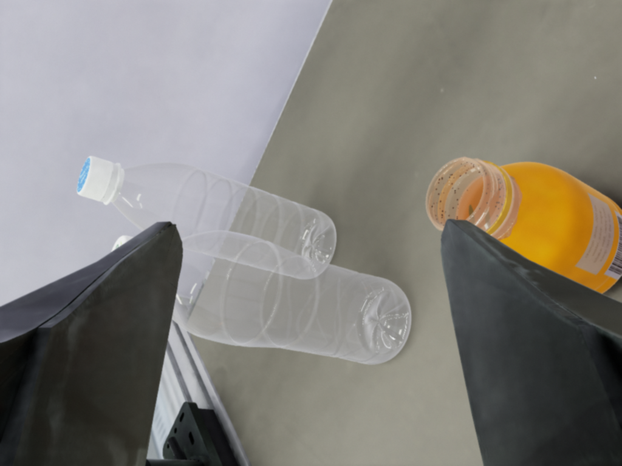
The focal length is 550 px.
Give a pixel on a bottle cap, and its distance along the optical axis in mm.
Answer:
(100, 176), 387 mm

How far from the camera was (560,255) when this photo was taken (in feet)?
0.828

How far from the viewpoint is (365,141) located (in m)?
0.499

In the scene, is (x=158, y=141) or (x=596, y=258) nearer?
(x=596, y=258)

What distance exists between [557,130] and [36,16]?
1.708ft

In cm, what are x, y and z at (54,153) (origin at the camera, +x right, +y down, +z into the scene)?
(-29.6, -9.1, 63.1)

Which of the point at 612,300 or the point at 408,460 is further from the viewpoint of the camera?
the point at 408,460

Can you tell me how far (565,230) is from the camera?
0.817 ft

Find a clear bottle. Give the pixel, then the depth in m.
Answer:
(374, 325), 0.369 m

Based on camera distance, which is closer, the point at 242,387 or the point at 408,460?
the point at 408,460

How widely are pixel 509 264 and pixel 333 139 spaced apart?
0.446 meters

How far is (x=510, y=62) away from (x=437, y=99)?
66mm

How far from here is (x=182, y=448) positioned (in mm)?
561

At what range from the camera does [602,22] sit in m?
0.336

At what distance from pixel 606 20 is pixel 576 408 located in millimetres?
329

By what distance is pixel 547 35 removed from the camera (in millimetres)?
366

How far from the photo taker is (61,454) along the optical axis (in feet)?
0.276

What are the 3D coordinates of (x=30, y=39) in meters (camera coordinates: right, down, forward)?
(-0.295, -0.204, 0.575)

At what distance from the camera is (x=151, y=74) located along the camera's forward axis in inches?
25.24
